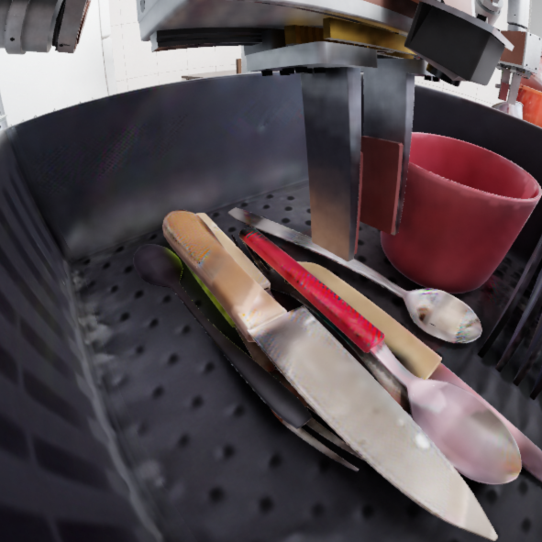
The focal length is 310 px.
Seen from the camera, which is farther off, the steel tablespoon seen at (463, 320) or the kitchen knife seen at (313, 344)?
Answer:
the steel tablespoon
the camera and the black-handled utensil seen at (264, 384) more than 300 mm apart?
Answer:
no
I'd like the distance from the camera to the red handled spoon seen at (452, 420). (in mm)
Answer:
~104 mm
How much distance separates the camera from the point at (433, 205)? (in mm)
Answer:
~134 mm
Estimate how far from the lens the point at (12, 13) is. (in mm)
Answer:
~128 mm
